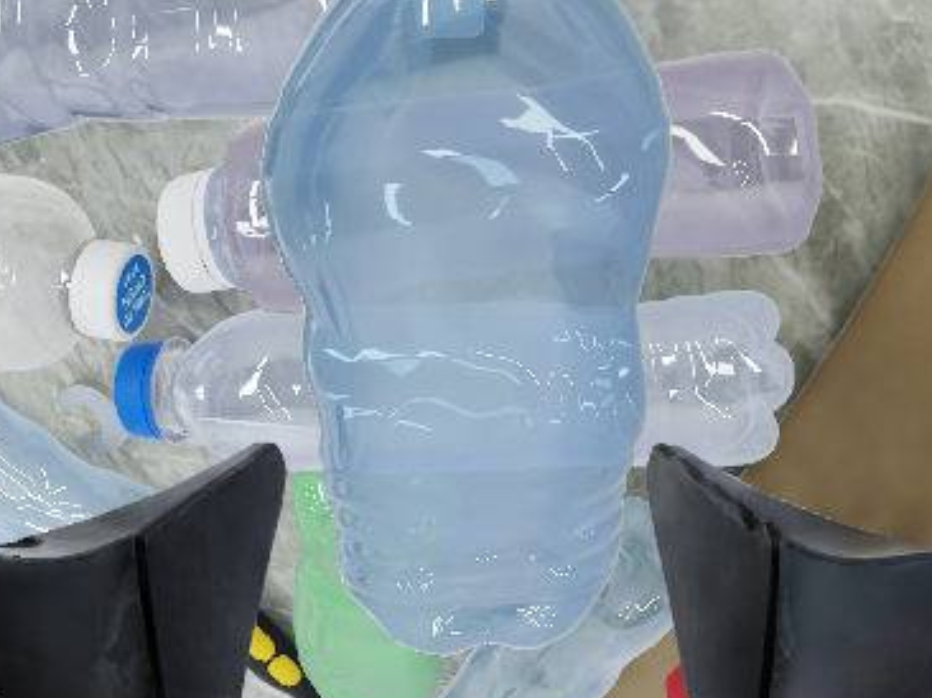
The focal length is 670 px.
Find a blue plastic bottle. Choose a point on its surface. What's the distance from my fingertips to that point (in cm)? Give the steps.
Where the fingertips would meet: pixel (465, 439), depth: about 14.3 cm
Blue plastic bottle: pixel (418, 217), depth: about 11.5 cm
Ahead = object depth - fingertip depth = 11.5 - 14.3 = -2.8 cm
Right of the fingertips: about -0.7 cm
Down from the fingertips: about -4.4 cm
Total distance = sqrt(ahead^2 + right^2 + down^2) = sqrt((-2.8)^2 + (-0.7)^2 + (-4.4)^2) = 5.3 cm
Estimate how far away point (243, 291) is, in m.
0.22
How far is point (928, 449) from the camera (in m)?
0.15
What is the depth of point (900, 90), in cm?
18.2
